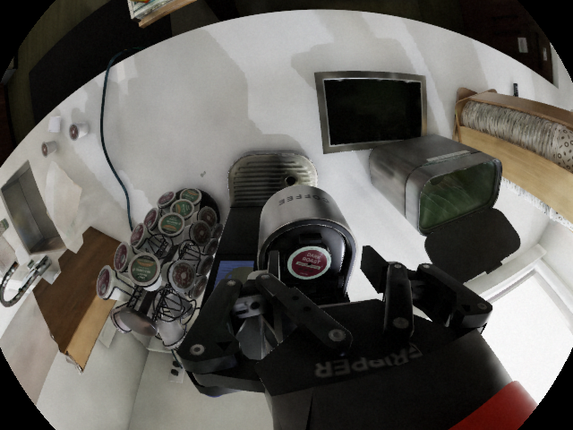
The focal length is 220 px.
How far apart, point to point, are the silver bin at column 467, row 247 and pixel column 213, row 57 (cm)?
about 62.2 cm

depth check: the black coffee pod carousel at column 137, row 317 vs the paper sheet at column 58, row 207, which is farther
the paper sheet

Which has the lower depth value, pixel column 514, row 218 or the silver bin at column 467, row 247?
the silver bin at column 467, row 247

Not the pixel distance, the real one: how far is the black coffee pod carousel at column 137, row 317 from the paper sheet at column 58, row 207 (cm)?
about 69.3 cm

How much is the distance from pixel column 514, row 218 to pixel column 237, row 143 (cm)?
about 124.5 cm

I'm wondering how far pixel column 130, row 176 is from pixel column 528, row 219. Give it in cm.
about 177.2 cm

